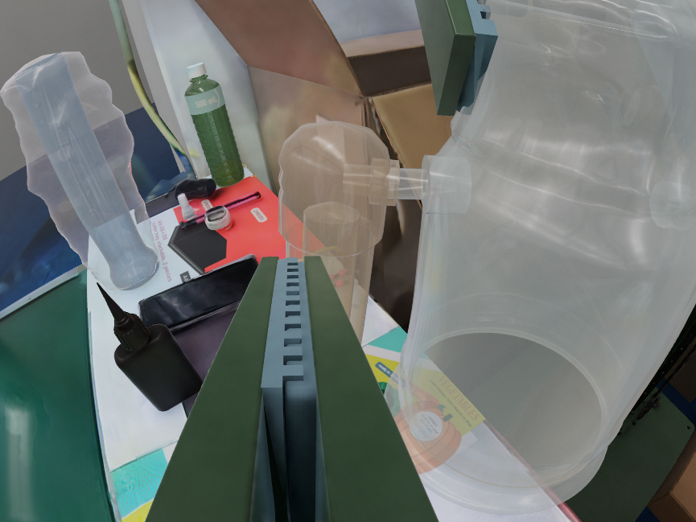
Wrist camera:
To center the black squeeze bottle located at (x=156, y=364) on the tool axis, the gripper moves 12 cm to the left and 14 cm down.
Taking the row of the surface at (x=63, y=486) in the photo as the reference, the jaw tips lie above it.
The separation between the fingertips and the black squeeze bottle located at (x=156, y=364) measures 28 cm.
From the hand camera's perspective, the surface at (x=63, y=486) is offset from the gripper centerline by 28 cm down.
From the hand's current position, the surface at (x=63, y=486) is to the left.
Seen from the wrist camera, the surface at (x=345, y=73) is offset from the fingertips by 6 cm to the right.
